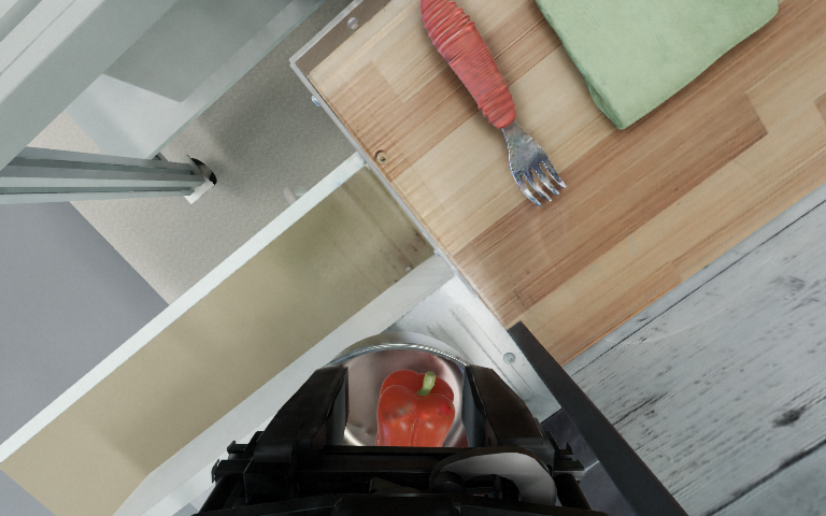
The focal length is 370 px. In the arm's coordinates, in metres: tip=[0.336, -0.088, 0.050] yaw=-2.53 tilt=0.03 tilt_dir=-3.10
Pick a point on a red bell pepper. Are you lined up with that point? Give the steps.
Red bell pepper: at (428, 416)
Spot straight below the gripper: (403, 333)
Gap right in the picture ≈ 0.012 m
Gap up in the picture ≈ -0.033 m
Picture right, in the arm's axes = (cos(yaw), sin(yaw)) = (cos(-2.53), sin(-2.53)) = (-0.819, -0.574)
Picture up, in the arm's axes = (-sin(yaw), cos(yaw)) = (0.574, -0.819)
Move = gap right · picture right + gap up · picture up = 0.012 · (-0.819, -0.574) + (-0.033) · (0.574, -0.819) = (-0.029, 0.020) m
Goal = tip + move = (0.336, -0.088) + (-0.029, 0.020) = (0.307, -0.068) m
Distance to move = √((-0.029)² + 0.020²) = 0.035 m
Lined up (within 0.02 m)? 0.035 ≥ 0.02, so no
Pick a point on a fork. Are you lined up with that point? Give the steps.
Fork: at (487, 86)
Spot straight below the gripper: (403, 333)
Gap right in the picture ≈ 0.046 m
Gap up in the picture ≈ 0.133 m
Picture right, in the arm's axes = (cos(yaw), sin(yaw)) = (cos(-2.53), sin(-2.53)) = (-0.819, -0.574)
Picture up, in the arm's axes = (-sin(yaw), cos(yaw)) = (0.574, -0.819)
Move = gap right · picture right + gap up · picture up = 0.046 · (-0.819, -0.574) + 0.133 · (0.574, -0.819) = (0.039, -0.135) m
Goal = tip + move = (0.336, -0.088) + (0.039, -0.135) = (0.375, -0.223) m
Distance to move = √(0.039² + (-0.135)²) = 0.141 m
Lined up (within 0.02 m)? 0.141 ≥ 0.02, so no
